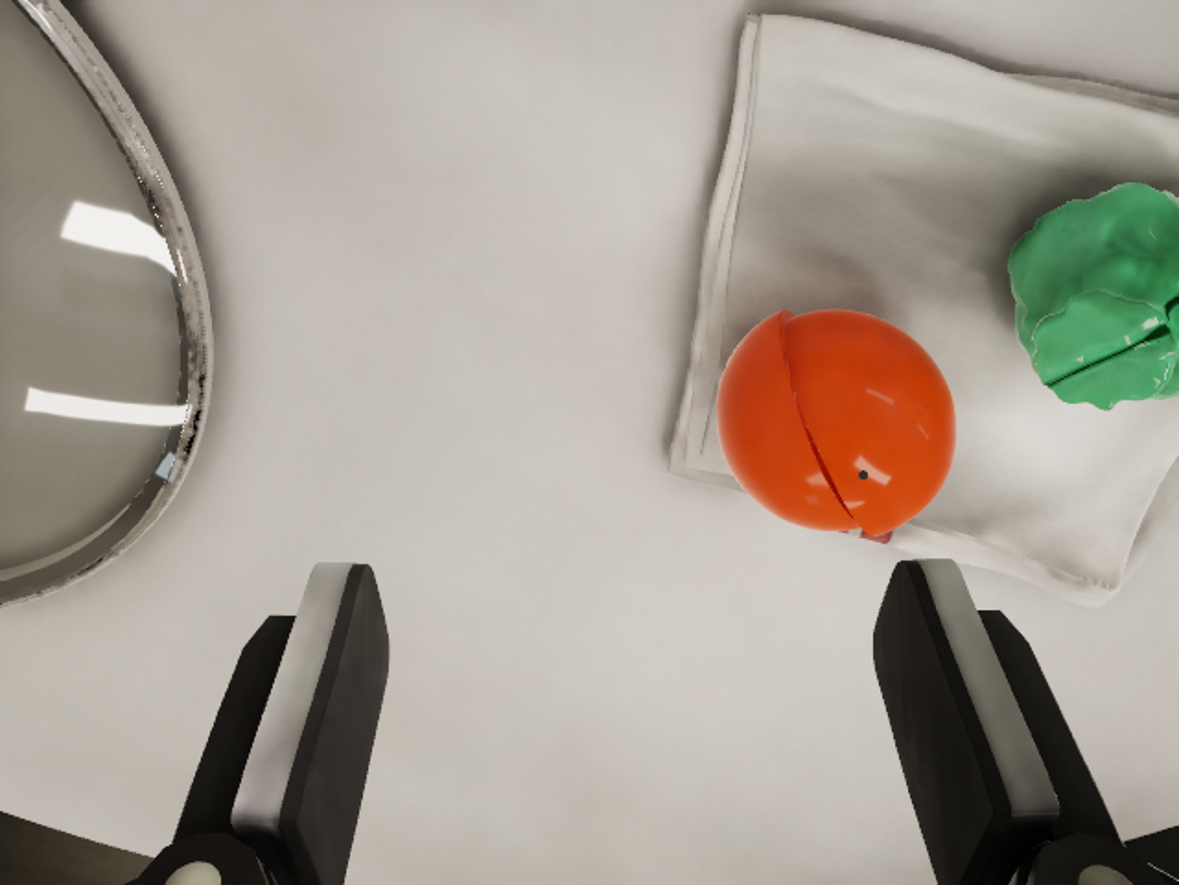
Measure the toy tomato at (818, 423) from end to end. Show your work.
Physical span ≈ 5.7 cm
Edges: (717, 423), (957, 423)
Span in the image = 957 − 717 = 240 px
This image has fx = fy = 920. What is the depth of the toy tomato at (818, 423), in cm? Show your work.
Depth = focal length × physical span / span in the image = 920 × 5.7 / 240 = 21.9 cm
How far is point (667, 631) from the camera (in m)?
0.328
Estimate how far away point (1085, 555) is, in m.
0.270
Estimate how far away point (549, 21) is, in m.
0.221
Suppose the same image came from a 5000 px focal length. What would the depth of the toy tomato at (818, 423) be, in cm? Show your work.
Depth = focal length × physical span / span in the image = 5000 × 5.7 / 240 = 118.8 cm
